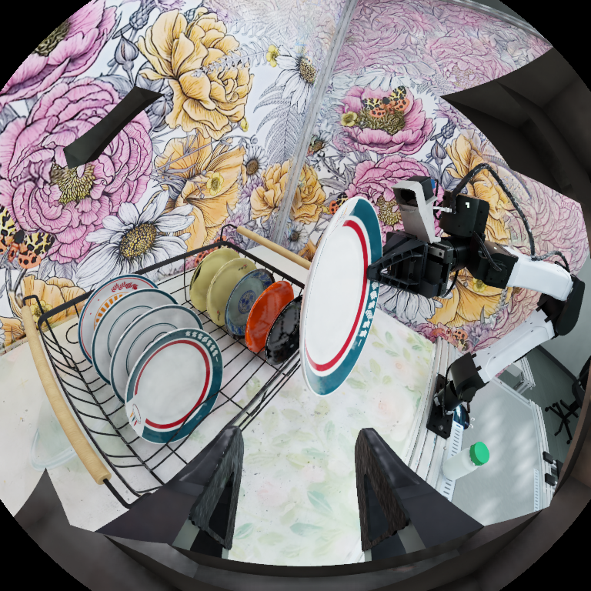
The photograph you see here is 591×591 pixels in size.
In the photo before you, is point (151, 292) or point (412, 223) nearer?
point (412, 223)

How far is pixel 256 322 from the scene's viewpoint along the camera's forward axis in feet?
1.52

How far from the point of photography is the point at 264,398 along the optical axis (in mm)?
320

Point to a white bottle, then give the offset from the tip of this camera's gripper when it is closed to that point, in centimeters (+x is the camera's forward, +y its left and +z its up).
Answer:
[454, 464], offset (24.1, -30.7, -27.0)

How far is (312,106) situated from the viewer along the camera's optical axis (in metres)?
0.68

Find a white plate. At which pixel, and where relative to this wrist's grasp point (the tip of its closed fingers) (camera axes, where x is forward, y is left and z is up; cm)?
(334,278), offset (11.3, -3.0, 7.3)

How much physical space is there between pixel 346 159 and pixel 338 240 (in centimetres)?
68.3

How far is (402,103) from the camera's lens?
55.1 centimetres

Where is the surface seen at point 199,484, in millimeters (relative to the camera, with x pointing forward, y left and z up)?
(50, 26, -52)

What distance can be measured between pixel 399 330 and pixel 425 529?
2.460 feet

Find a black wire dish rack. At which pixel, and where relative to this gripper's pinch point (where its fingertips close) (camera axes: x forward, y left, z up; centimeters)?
[88,452], offset (2.8, 16.6, -6.6)

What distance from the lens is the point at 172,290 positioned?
1.896 ft

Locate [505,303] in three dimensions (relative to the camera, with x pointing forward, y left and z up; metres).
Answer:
(0.593, -0.677, -0.026)

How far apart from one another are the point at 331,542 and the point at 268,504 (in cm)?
11.6

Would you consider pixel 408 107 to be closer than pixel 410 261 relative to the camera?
No

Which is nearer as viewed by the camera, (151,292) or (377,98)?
(151,292)

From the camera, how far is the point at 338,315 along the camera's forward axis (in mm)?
230

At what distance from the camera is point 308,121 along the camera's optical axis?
0.72 m

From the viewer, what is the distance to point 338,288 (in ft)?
0.70

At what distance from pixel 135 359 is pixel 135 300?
0.09 m
